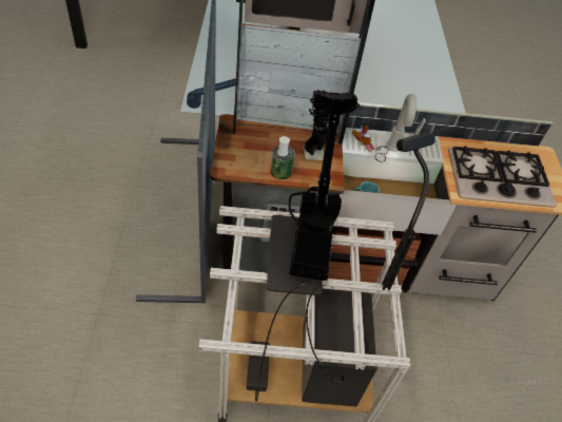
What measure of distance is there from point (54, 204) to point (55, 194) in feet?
0.166

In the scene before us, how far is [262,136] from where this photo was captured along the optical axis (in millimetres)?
1715

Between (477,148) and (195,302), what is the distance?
107.4 cm

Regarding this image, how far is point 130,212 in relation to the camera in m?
2.140

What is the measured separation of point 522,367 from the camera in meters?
1.873

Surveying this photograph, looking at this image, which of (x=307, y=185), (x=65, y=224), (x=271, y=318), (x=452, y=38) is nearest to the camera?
(x=307, y=185)

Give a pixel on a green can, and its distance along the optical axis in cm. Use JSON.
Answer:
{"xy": [281, 173], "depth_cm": 158.4}

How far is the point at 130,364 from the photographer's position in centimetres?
174.0

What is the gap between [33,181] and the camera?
219.4 cm

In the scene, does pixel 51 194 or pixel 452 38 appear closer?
pixel 51 194

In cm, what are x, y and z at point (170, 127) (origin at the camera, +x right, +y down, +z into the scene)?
(-50.7, -38.4, 248.3)

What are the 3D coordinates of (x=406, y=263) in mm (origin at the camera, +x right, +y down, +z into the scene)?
(429, 178, 1878)

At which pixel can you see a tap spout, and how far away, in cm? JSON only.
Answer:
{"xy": [411, 101], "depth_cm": 154.1}

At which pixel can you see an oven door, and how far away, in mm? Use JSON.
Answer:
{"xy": [483, 242], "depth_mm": 1770}

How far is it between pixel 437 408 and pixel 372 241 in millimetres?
650

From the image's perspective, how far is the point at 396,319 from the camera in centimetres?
136.7

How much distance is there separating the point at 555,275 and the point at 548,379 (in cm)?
45.5

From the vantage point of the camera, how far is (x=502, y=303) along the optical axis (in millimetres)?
2035

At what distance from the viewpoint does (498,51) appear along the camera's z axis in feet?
10.353

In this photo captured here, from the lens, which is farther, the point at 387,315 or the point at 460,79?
the point at 460,79

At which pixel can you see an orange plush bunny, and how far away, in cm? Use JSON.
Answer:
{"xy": [362, 138], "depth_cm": 172.1}
